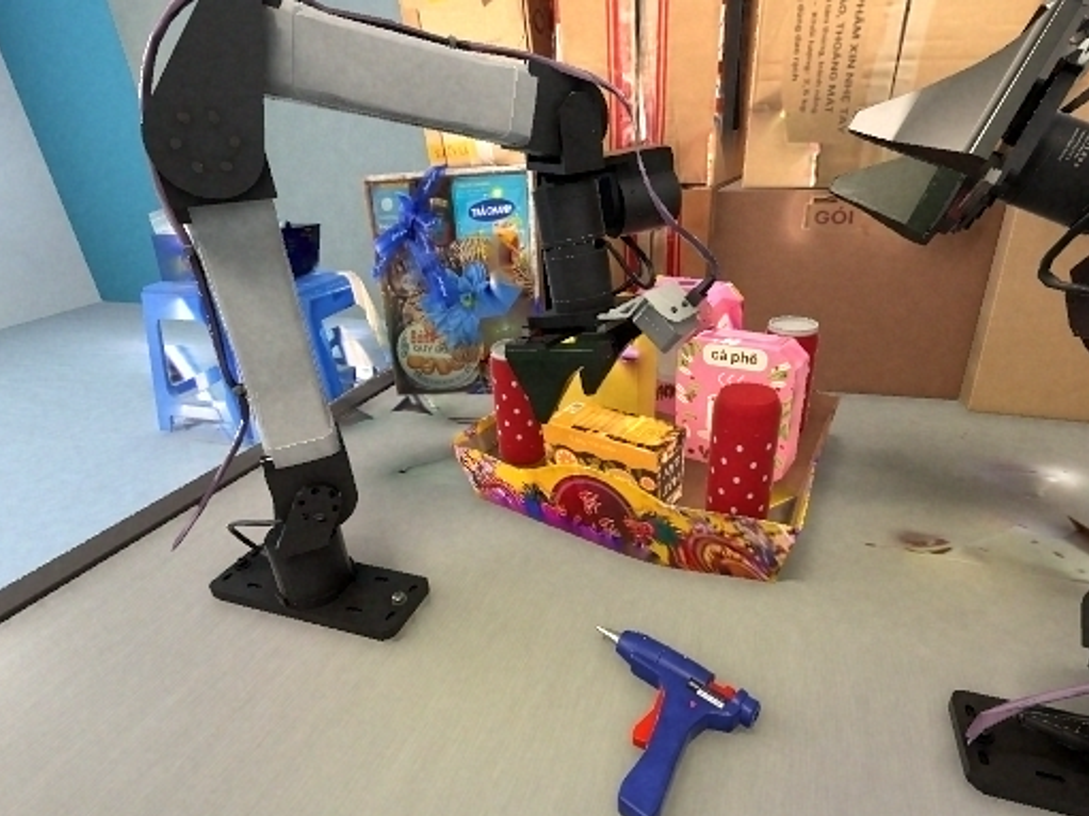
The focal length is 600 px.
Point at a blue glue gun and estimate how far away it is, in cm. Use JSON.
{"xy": [653, 659], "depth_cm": 45.0}
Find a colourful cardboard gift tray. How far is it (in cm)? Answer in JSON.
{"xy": [597, 512], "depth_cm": 57.8}
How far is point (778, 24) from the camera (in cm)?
73.2
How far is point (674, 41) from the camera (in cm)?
75.2
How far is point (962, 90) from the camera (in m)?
0.354
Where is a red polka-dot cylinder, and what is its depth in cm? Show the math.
Location: (742, 465)
Endpoints: (709, 444), (775, 453)
Apparent size = √((775 − 709)² + (453 − 444)²) = 67 px
True size ≈ 5.6 cm
Distance from the camera = focal length × true size / apparent size = 600 × 5.6 / 67 = 50.1 cm
